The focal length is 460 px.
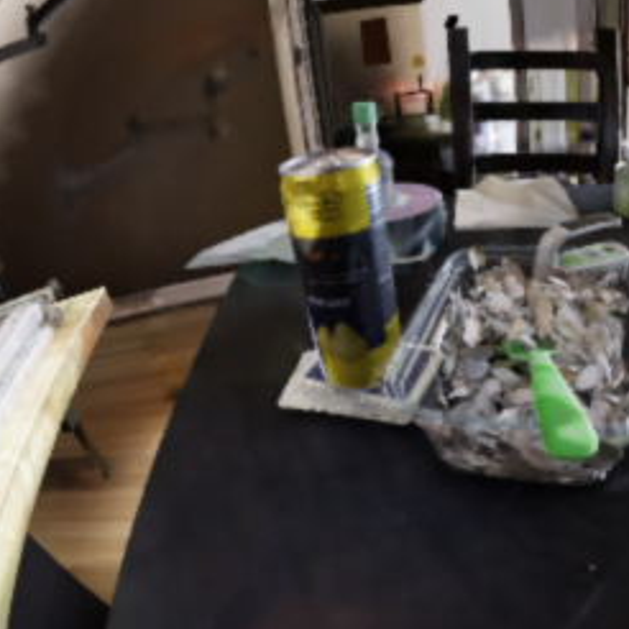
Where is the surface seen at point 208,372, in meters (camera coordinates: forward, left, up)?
(0.381, 0.091, -0.047)

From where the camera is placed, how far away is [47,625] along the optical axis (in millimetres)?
252

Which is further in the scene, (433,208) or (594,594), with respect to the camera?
(433,208)

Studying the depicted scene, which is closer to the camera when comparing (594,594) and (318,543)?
(594,594)

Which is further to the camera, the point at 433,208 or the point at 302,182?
the point at 433,208

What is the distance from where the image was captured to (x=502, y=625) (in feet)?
0.504

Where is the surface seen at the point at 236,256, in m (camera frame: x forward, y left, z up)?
(0.556, 0.097, 0.069)

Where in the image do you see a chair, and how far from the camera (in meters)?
(466, 65), 0.919 meters

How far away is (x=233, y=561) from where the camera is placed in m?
0.220

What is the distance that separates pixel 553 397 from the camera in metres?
0.171

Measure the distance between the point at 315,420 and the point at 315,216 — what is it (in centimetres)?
13.8

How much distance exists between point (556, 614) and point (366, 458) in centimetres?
14.0

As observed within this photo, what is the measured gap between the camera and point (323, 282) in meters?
0.254

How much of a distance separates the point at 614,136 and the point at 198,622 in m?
1.130

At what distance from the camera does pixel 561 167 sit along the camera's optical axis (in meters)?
0.929

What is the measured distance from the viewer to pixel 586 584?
0.154 meters

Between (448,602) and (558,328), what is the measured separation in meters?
0.172

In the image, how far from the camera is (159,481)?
28.3 cm
